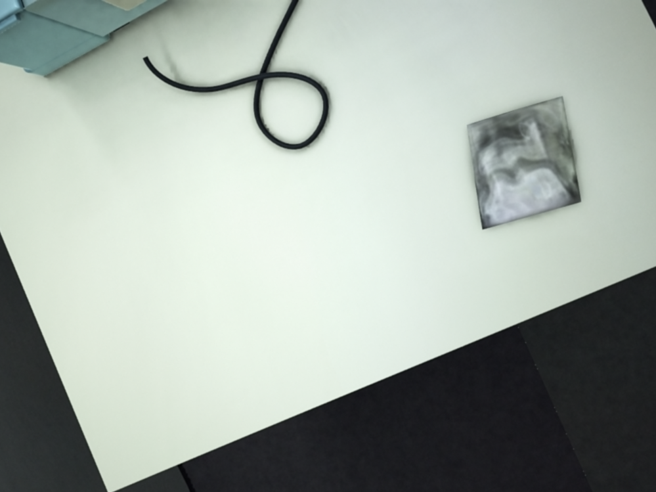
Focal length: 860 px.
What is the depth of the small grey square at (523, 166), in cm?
101.1
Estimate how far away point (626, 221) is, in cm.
98.6
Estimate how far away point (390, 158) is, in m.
1.074
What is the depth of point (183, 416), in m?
1.193
